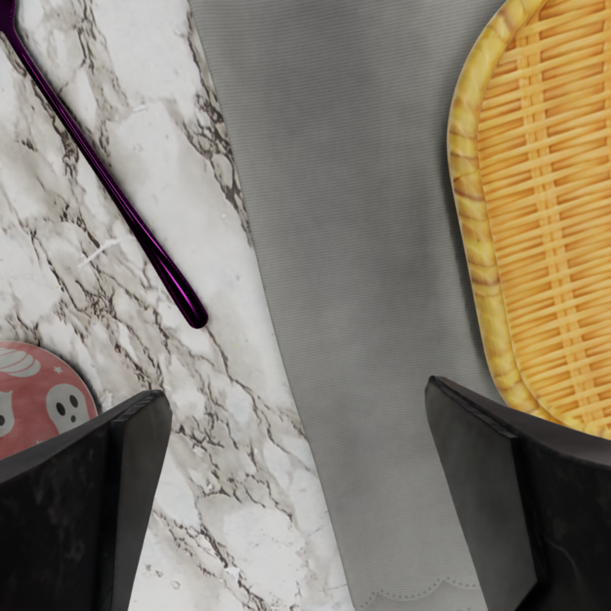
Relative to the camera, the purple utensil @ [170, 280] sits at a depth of 0.211 m.
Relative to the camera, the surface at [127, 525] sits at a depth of 0.112 m.
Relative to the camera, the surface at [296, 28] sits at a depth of 0.178 m.
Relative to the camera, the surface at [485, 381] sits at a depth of 0.209 m.
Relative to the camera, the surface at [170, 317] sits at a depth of 0.219 m.
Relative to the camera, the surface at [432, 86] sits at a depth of 0.180 m.
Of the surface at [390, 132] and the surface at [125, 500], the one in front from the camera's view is the surface at [125, 500].
